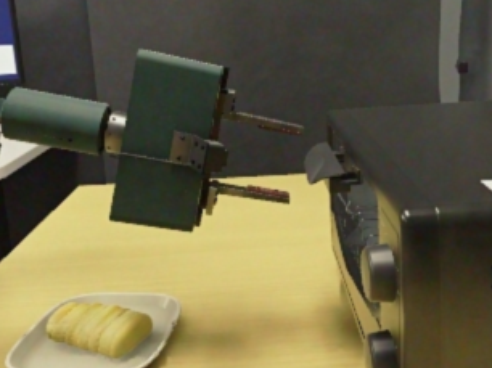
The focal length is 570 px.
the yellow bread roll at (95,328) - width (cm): 4.4
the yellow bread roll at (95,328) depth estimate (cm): 54.1
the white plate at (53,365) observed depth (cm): 52.6
